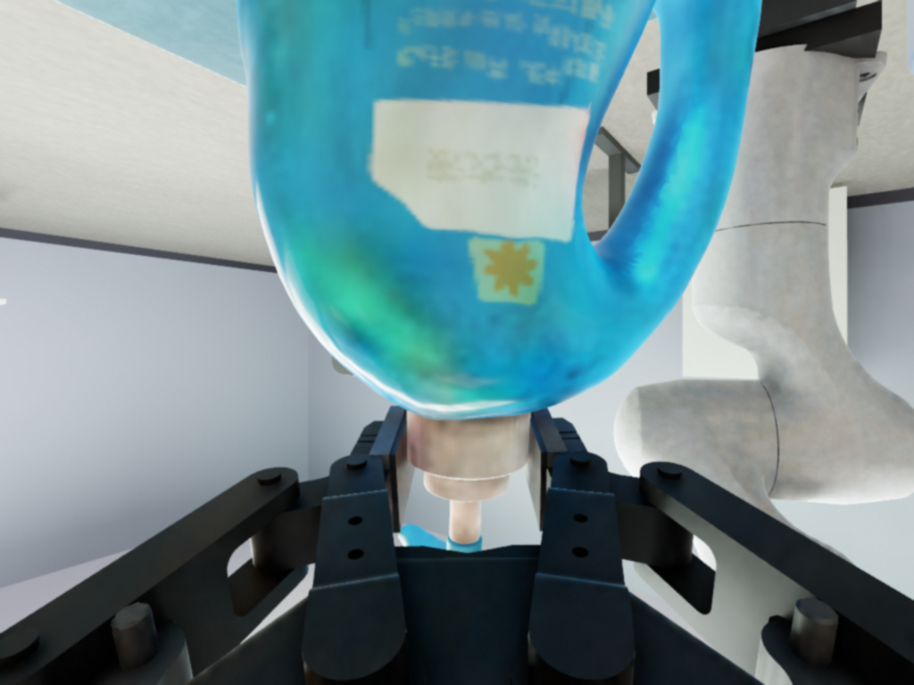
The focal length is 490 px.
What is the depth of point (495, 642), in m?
0.066
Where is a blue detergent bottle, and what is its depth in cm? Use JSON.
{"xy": [374, 248], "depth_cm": 10.2}
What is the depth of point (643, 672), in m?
0.061
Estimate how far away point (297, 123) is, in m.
0.100
